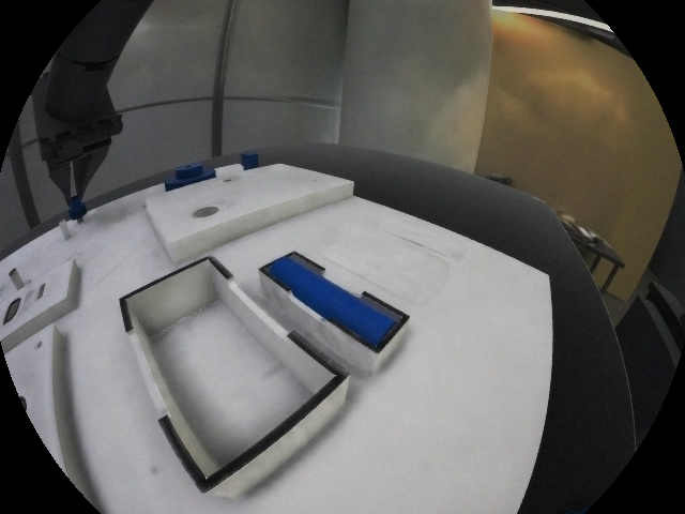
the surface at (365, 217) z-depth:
168 millimeters
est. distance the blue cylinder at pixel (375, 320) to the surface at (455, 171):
452 millimeters
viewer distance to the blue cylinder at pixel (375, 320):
69 millimeters
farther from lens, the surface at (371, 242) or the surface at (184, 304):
the surface at (371, 242)
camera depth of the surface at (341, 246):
132 millimeters
